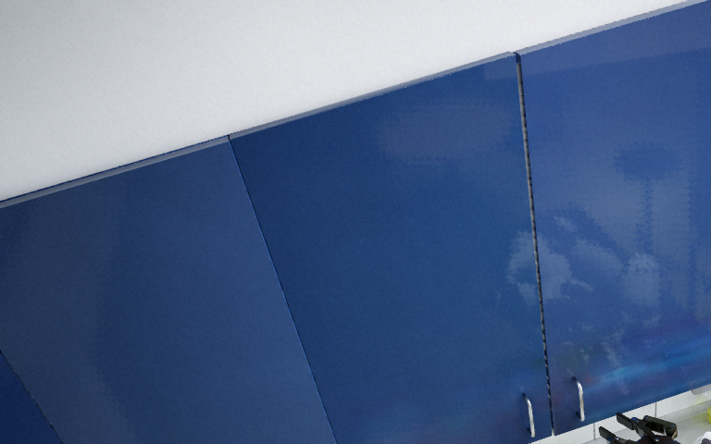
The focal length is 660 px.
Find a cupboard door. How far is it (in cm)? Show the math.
Pixel: (369, 237)
Edges: (291, 314), (533, 243)
Size in the image = √((533 - 291)² + (314 - 243)²) = 252 px
Real size ≈ 42.7 cm
Distance from the camera = focal length × real size / size in the image = 660 × 42.7 / 252 = 111.8 cm
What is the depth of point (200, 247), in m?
0.995
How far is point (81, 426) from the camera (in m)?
1.110
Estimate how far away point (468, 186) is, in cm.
104.4
